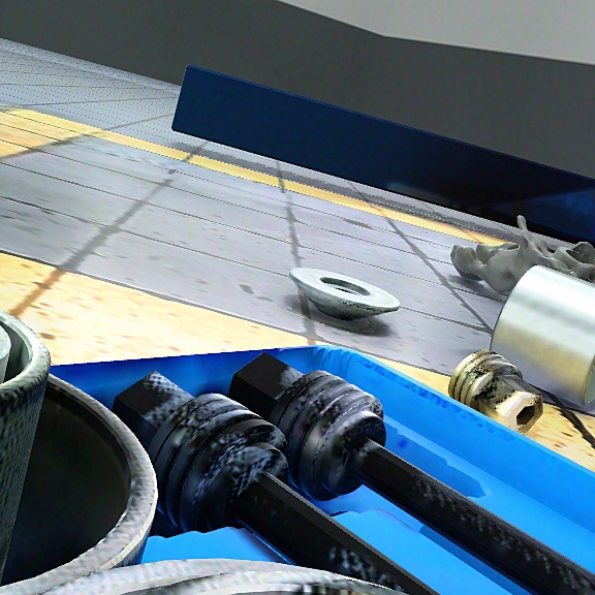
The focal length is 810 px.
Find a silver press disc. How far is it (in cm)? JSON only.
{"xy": [337, 299], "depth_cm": 50.9}
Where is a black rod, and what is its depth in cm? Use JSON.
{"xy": [338, 458], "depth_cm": 20.2}
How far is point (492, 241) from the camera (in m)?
1.296
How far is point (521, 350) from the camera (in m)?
0.485
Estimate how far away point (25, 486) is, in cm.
15.0
